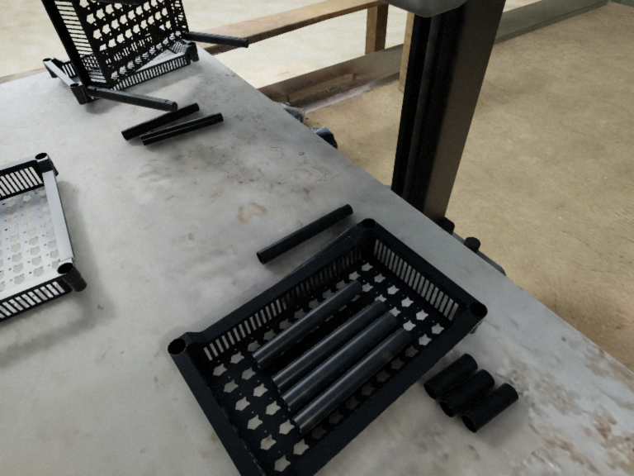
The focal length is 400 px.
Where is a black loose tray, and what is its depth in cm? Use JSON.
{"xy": [234, 432], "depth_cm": 31.3}
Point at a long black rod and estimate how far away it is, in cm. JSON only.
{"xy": [163, 121], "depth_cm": 68.3}
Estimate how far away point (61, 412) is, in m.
0.372
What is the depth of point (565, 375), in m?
0.379
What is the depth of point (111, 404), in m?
0.375
